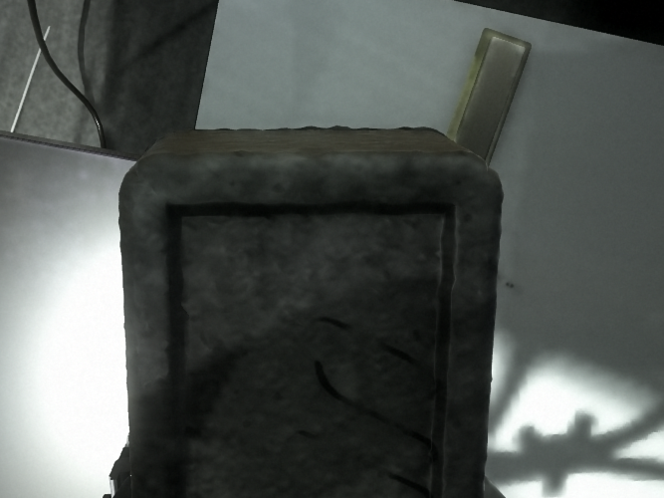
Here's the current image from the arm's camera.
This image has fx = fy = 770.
How far does the camera sit from point x=237, y=145? Reply in plain English.
The estimated depth of point x=237, y=145 from the camera is 104 millimeters.

How far does the camera sit from the dark grey eraser at x=367, y=417? Reply in plain English.
The estimated depth of the dark grey eraser at x=367, y=417 from the camera is 107 millimeters.

How far does the camera sit from point x=69, y=263? Reply in plain English.
The estimated depth of point x=69, y=263 from the camera is 253 millimeters.

How far does the camera sit from point x=610, y=74? Reply in plain English.
The estimated depth of point x=610, y=74 from the camera is 211 millimeters.

How far does the camera sit from point x=259, y=124? Reply in plain English.
The estimated depth of point x=259, y=124 from the camera is 204 millimeters.

How far does the camera sit from point x=547, y=169? Reply in plain English.
The estimated depth of point x=547, y=169 from the camera is 213 millimeters.

